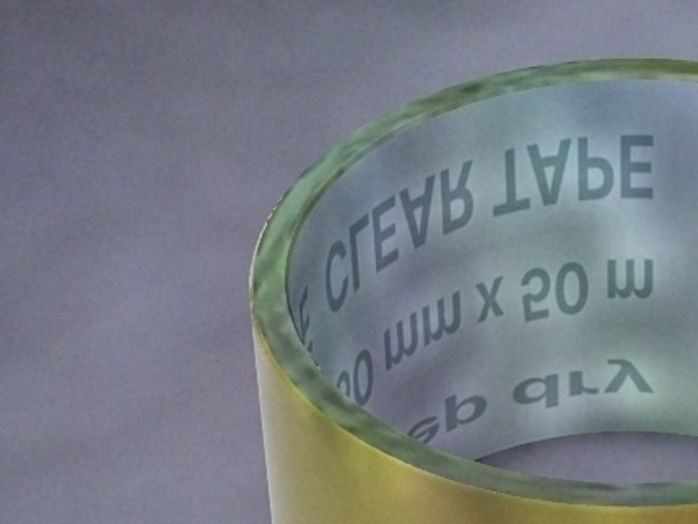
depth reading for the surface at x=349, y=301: 345 mm
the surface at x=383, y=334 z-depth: 355 mm
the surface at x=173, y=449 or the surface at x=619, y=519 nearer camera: the surface at x=619, y=519
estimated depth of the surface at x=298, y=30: 475 mm
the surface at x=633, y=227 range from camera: 361 mm
